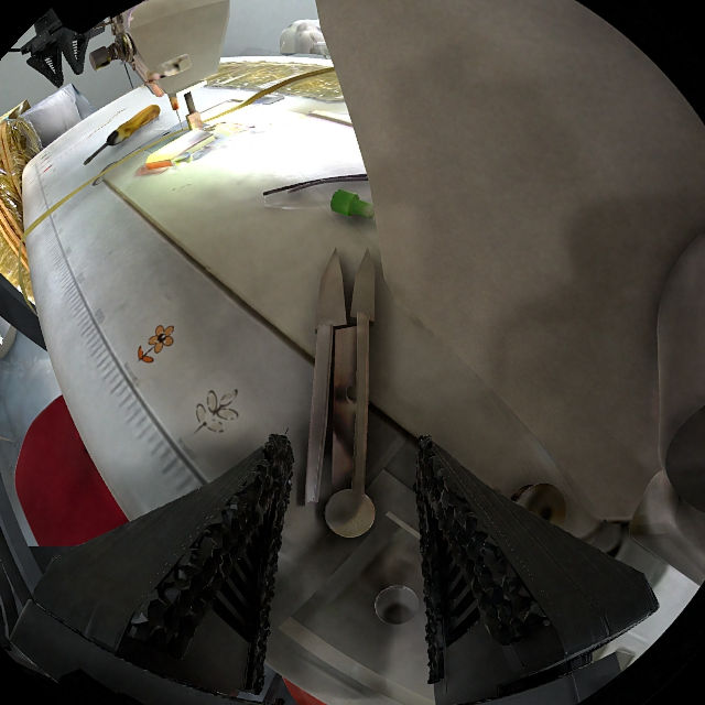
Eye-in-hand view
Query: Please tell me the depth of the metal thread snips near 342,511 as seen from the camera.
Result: 9.3 centimeters
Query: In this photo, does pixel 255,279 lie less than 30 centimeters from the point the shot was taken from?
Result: yes
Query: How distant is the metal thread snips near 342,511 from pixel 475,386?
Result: 7.1 centimeters
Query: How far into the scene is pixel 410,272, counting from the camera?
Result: 11.6 centimeters
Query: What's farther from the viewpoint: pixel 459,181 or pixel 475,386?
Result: pixel 475,386
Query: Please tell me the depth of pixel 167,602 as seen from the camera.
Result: 2.7 centimeters
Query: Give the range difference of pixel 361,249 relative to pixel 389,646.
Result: 6.5 centimeters
